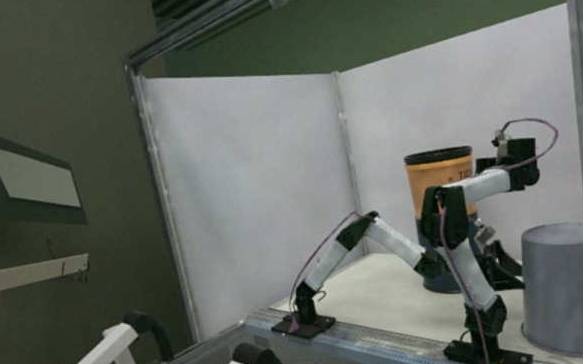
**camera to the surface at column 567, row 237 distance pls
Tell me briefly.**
Around 3.3 ft.

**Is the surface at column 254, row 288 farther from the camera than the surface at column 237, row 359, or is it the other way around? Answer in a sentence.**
The surface at column 254, row 288 sits farther back.

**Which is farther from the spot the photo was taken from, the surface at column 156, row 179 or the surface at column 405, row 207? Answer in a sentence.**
The surface at column 405, row 207, it's more distant.

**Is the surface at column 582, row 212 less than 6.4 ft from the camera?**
Yes

